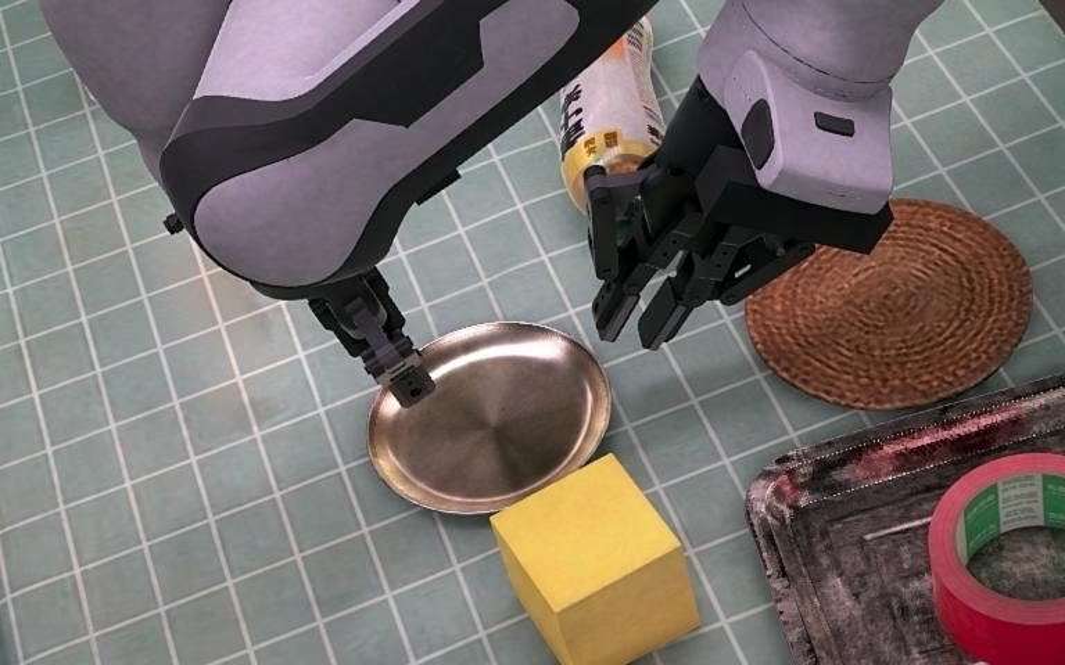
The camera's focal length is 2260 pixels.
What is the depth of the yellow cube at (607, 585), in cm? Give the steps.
Real size: about 9.6 cm
Opposite edges: (552, 483), (643, 653)
Size in pixels = sqrt((643 - 552)^2 + (653 - 483)^2) = 193 px
Depth = focal length * real size / size in pixels = 2260 * 9.6 / 193 = 112.4 cm
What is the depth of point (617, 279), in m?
1.175
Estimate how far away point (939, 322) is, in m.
1.237
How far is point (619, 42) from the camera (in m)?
1.361
